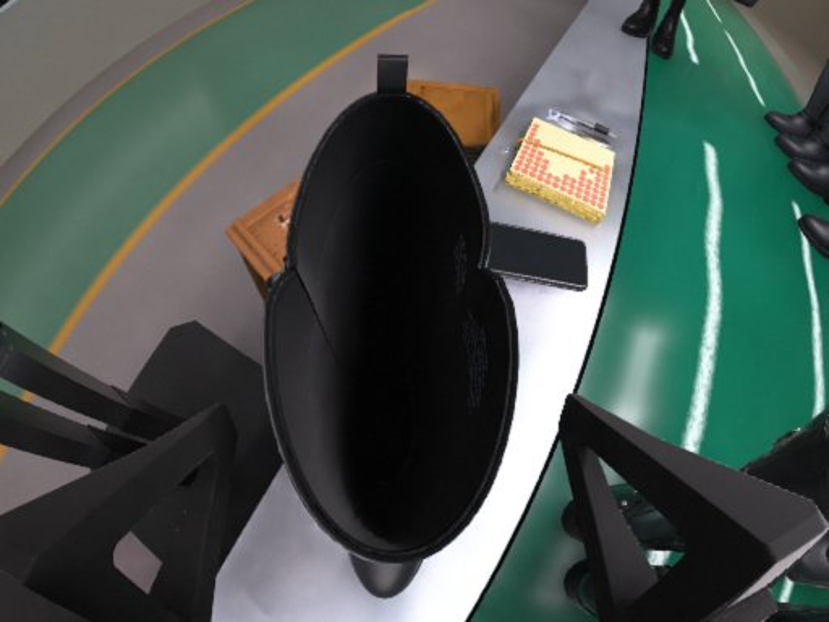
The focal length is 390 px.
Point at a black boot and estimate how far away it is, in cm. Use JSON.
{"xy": [413, 234], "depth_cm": 18.9}
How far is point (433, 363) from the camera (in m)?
0.180
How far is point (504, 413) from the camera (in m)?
0.081
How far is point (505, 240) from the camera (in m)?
0.491
